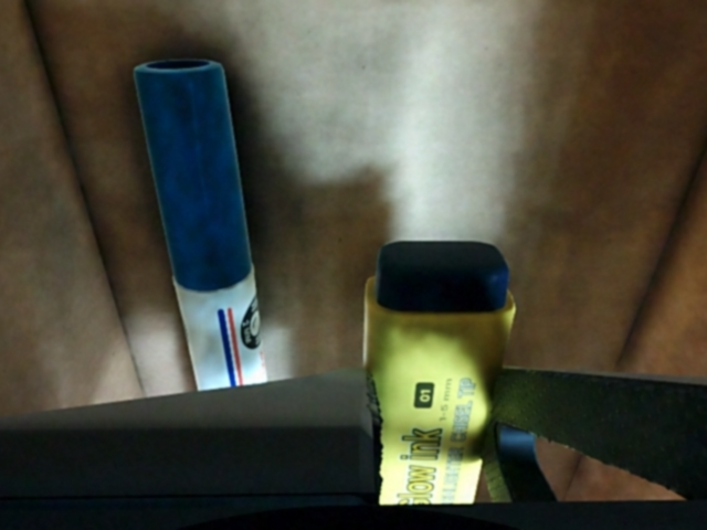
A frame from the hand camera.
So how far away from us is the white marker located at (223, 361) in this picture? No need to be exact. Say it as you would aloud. ten centimetres
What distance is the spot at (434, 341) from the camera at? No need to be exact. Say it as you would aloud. seven centimetres
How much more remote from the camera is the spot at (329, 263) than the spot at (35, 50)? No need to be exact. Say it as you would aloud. three centimetres
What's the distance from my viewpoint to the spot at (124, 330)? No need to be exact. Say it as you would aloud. eleven centimetres
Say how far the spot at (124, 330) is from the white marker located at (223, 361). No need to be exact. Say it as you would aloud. three centimetres
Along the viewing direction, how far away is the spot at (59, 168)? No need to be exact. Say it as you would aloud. nine centimetres
